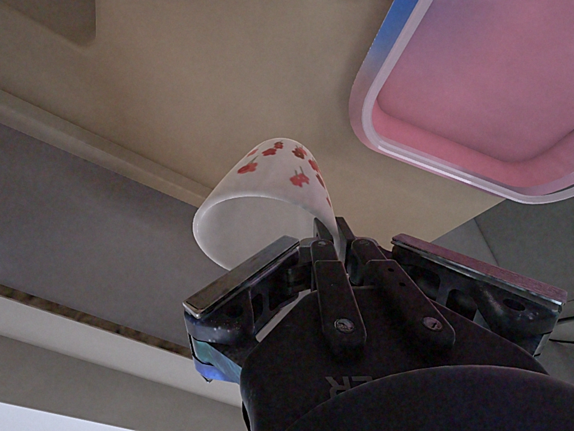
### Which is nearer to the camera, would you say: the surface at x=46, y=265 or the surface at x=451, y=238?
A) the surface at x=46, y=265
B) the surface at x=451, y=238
A)

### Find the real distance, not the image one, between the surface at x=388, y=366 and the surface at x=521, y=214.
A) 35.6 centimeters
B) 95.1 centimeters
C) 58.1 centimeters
B)

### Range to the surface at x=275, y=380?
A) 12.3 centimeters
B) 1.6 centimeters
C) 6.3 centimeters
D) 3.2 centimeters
C)

